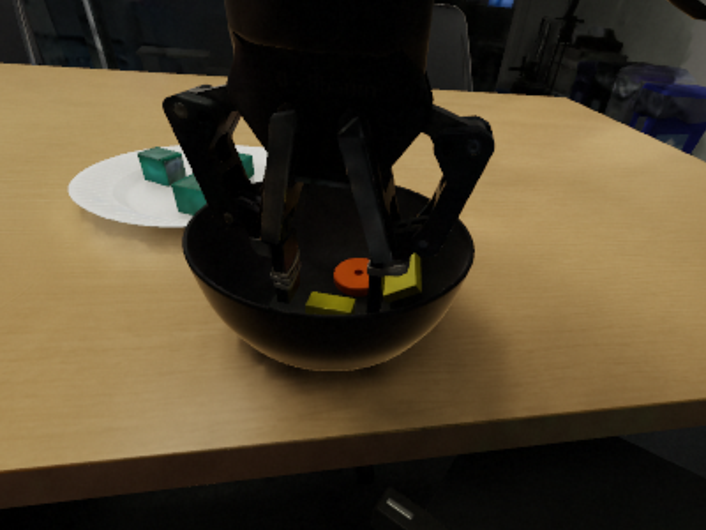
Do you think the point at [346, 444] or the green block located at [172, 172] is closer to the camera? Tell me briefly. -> the point at [346, 444]
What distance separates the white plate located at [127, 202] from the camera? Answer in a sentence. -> Its depth is about 41.5 cm.
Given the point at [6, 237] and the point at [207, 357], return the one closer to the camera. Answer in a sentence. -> The point at [207, 357] is nearer the lens.
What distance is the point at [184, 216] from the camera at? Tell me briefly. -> Depth: 39.8 cm.
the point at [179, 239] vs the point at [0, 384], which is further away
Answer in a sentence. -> The point at [179, 239] sits farther back.
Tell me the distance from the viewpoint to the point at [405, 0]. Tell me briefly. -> Close to 14.1 cm.
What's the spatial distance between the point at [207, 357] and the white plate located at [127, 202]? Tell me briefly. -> Best guess: 23.7 cm.
